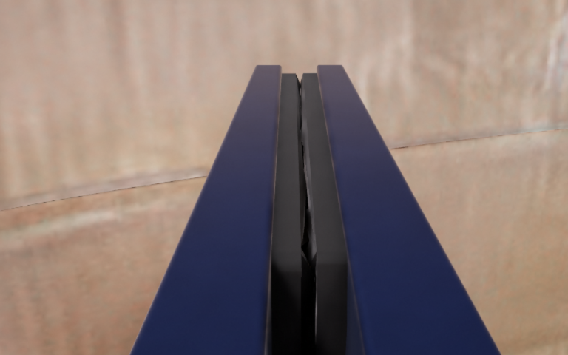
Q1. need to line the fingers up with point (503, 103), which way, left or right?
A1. Going by the photo, right.

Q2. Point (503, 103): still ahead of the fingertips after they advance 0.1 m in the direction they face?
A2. no

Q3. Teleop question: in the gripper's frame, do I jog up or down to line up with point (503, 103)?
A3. It's down in the gripper's frame.

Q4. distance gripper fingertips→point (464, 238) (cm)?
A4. That's about 11.0 cm.

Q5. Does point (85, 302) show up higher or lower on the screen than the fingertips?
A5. Point (85, 302) is lower in the picture.

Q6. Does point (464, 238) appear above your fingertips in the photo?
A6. No.

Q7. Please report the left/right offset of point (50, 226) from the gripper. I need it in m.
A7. 0.059 m left, more or less.

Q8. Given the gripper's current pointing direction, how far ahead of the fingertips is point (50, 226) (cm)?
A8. Around 4.5 cm to go.

